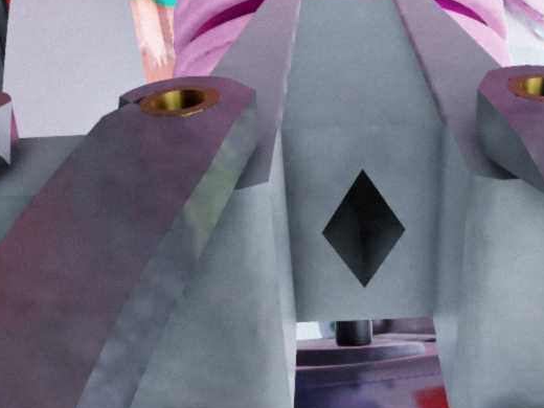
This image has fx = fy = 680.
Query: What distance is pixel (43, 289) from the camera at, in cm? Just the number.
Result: 2.9
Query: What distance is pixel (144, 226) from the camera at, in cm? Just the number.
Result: 3.3
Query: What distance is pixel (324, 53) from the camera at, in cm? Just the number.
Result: 7.5
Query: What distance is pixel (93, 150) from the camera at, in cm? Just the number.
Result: 4.2
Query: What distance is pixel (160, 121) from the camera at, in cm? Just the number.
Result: 4.5
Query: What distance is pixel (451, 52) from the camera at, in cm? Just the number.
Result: 6.9
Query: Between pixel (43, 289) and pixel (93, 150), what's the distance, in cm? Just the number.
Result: 1.5
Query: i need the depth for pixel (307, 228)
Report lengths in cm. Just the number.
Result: 6.2
